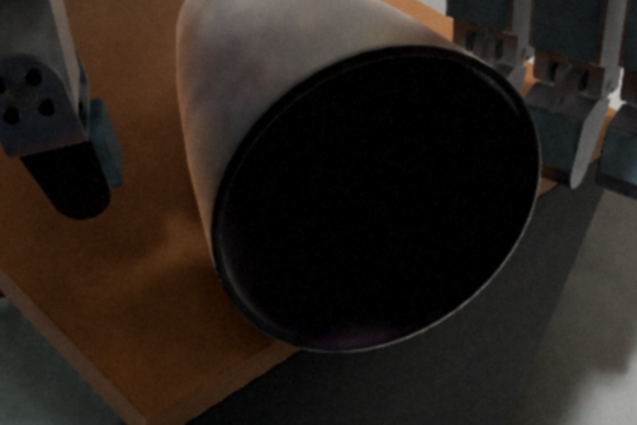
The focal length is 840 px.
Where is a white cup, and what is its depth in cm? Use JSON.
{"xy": [338, 119], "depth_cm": 30.8}
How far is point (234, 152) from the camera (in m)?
0.191
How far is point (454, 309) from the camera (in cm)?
24.7
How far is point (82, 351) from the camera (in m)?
0.223
